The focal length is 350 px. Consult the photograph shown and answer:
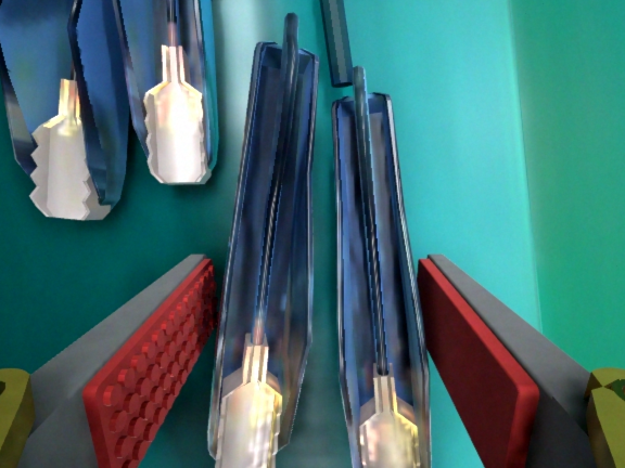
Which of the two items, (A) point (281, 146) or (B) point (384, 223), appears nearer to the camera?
(A) point (281, 146)

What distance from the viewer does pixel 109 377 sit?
2.15 inches

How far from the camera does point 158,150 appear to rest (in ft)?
0.375

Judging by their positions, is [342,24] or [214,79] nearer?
[342,24]

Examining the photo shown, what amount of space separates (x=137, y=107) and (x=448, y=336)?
0.108 m

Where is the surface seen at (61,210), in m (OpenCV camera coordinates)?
(-0.080, -0.007, 0.113)

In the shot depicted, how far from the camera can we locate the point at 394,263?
0.112 metres

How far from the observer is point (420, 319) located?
0.088 meters

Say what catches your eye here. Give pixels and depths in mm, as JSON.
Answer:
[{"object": "dark blue cable connector", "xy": [158, 73], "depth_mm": 123}]

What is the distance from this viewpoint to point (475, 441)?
64 millimetres

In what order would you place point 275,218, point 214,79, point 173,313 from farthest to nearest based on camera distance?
point 214,79, point 275,218, point 173,313

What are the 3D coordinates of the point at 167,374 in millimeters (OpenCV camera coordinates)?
(-30, 29, 73)

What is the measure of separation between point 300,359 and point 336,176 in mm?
51

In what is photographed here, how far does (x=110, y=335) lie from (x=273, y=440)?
0.064m

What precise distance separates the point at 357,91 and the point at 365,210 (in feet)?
0.106

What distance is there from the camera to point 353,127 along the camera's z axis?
4.34 inches

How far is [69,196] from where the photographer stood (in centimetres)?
11.3

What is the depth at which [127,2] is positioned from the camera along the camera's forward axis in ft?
0.332
